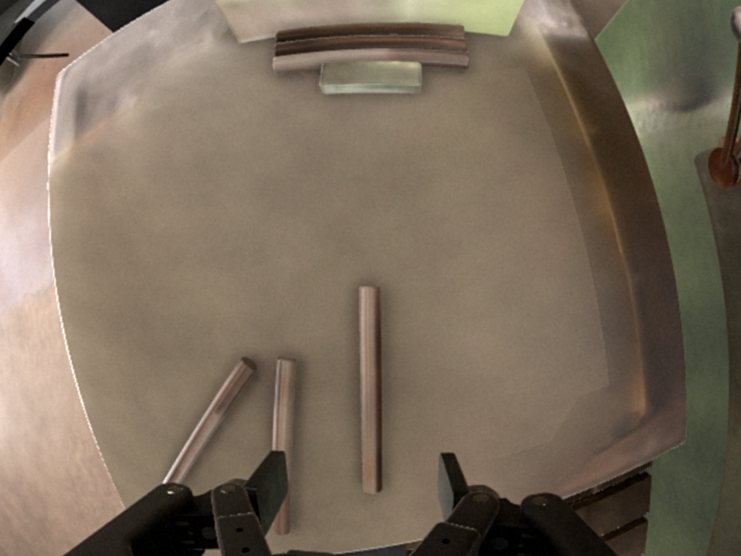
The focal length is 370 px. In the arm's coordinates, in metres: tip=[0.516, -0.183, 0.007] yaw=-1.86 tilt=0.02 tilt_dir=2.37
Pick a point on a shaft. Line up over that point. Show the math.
Shaft: pixel (366, 310)
Going straight down, the gripper lands at: (369, 429)
Error right in the picture ≈ -0.002 m
Error up in the picture ≈ 0.068 m
Picture right, in the arm's axes = (cos(yaw), sin(yaw)) = (cos(-1.86), sin(-1.86)) = (-0.285, -0.958)
Picture up, in the arm's axes = (-sin(yaw), cos(yaw)) = (0.958, -0.285)
Move = error right × picture right + error up × picture up = -0.002 × (-0.285, -0.958) + 0.068 × (0.958, -0.285) = (0.066, -0.017) m
New position = tip + move = (0.516, -0.183) + (0.066, -0.017) = (0.582, -0.200) m
Distance to move = √(0.066² + (-0.017)²) = 0.068 m
Lined up before moving (within 0.02 m)? 0.068 ≥ 0.02, so no
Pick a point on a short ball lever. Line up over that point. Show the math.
Short ball lever: pixel (727, 175)
Going straight down, the gripper lands at: (369, 429)
Error right in the picture ≈ 0.364 m
Error up in the picture ≈ 0.213 m
Picture right, in the arm's axes = (cos(yaw), sin(yaw)) = (cos(-1.86), sin(-1.86)) = (-0.285, -0.958)
Picture up, in the arm's axes = (-sin(yaw), cos(yaw)) = (0.958, -0.285)
Move = error right × picture right + error up × picture up = 0.364 × (-0.285, -0.958) + 0.213 × (0.958, -0.285) = (0.100, -0.409) m
New position = tip + move = (0.516, -0.183) + (0.100, -0.409) = (0.616, -0.592) m
Distance to move = √(0.100² + (-0.409)²) = 0.421 m
Lined up before moving (within 0.02 m)? 0.421 ≥ 0.02, so no
